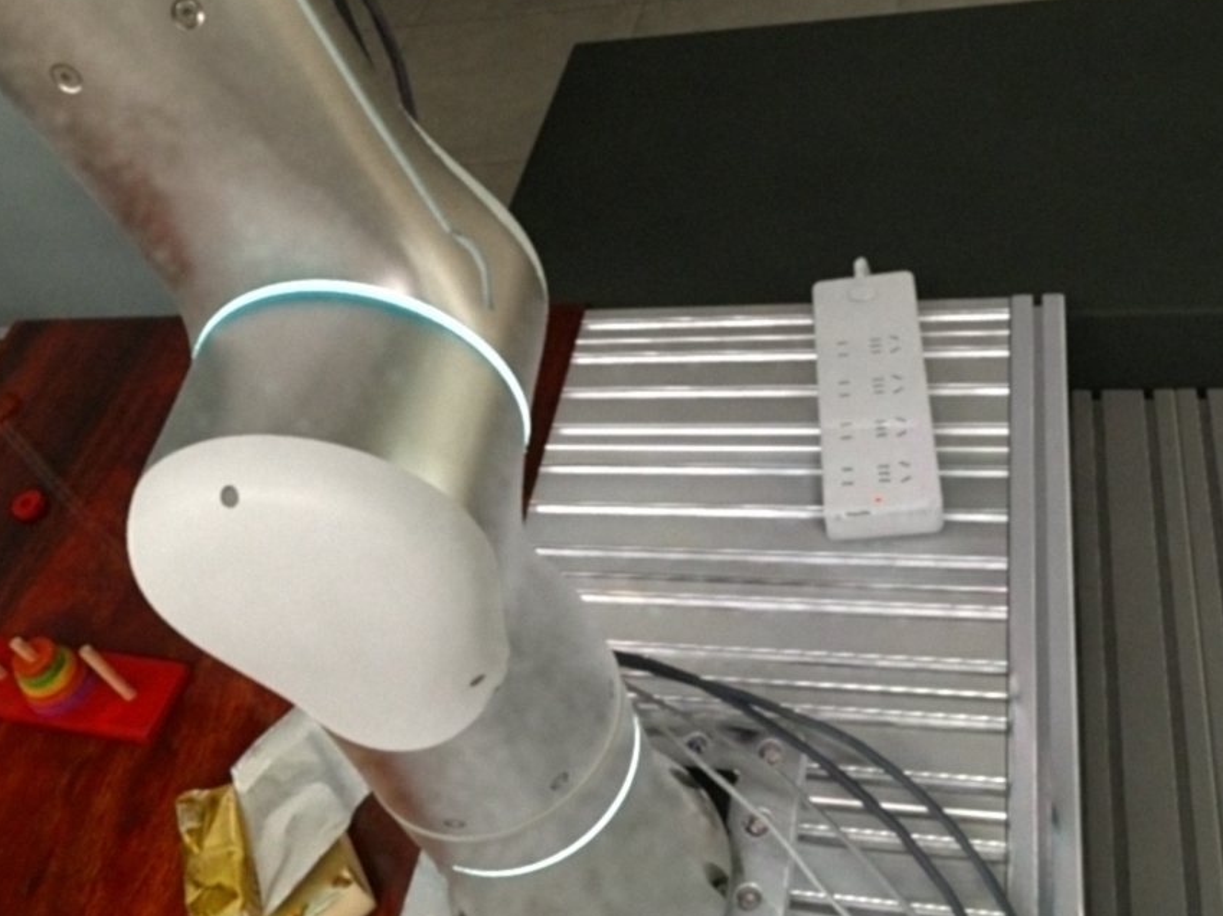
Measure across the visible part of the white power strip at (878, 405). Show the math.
Physical size ≈ 7.7 cm
Edges: (819, 410), (928, 401)
Size in the image = √((928 − 819)² + (410 − 401)²) = 109 px
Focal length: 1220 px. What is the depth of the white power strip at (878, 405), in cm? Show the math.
Depth = focal length × physical size ÷ size in the image = 1220 × 7.7 ÷ 109 = 86.2 cm
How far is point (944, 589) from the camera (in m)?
0.806
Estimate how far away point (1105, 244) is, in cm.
106.2
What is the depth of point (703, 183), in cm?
124.1
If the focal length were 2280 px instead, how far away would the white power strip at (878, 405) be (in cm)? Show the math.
Depth = focal length × physical size ÷ size in the image = 2280 × 7.7 ÷ 109 = 161.1 cm
